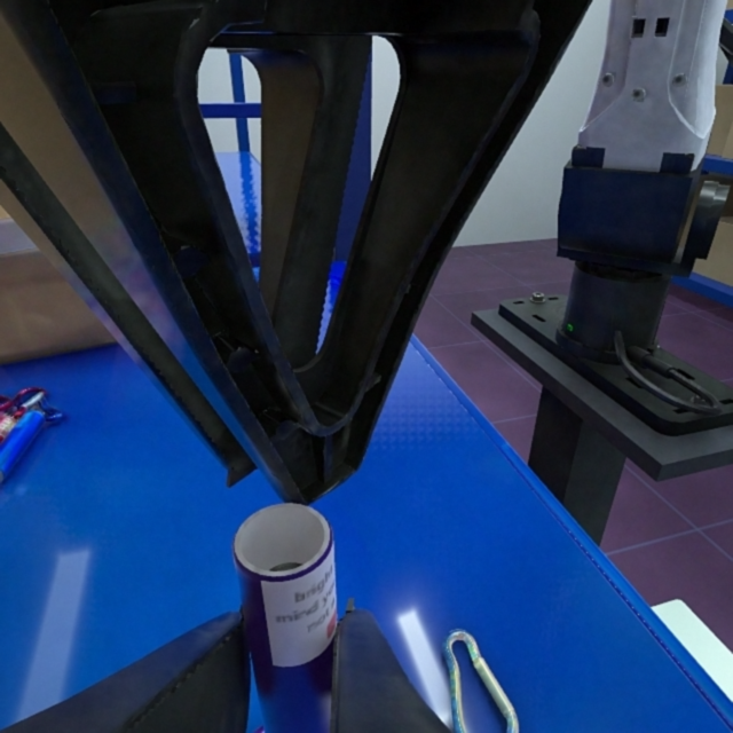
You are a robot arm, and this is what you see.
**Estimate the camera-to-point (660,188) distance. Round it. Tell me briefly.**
Roughly 28 cm.

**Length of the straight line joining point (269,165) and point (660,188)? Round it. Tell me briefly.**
Straight line: 27 cm.

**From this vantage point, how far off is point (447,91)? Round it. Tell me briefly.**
It's about 6 cm away.

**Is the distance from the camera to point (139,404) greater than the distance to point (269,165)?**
yes

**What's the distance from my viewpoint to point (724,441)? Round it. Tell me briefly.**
Depth: 30 cm.

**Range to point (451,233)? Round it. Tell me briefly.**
About 7 cm from the camera.

